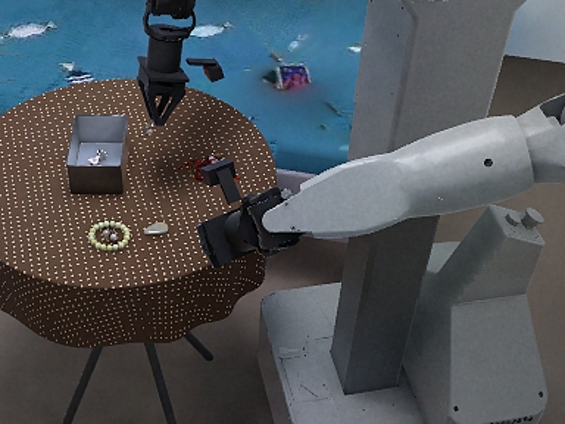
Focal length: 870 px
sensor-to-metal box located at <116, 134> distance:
166cm
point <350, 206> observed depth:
106cm
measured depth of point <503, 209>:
170cm
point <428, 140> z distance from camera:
107cm
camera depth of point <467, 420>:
170cm
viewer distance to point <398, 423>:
181cm
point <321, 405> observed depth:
183cm
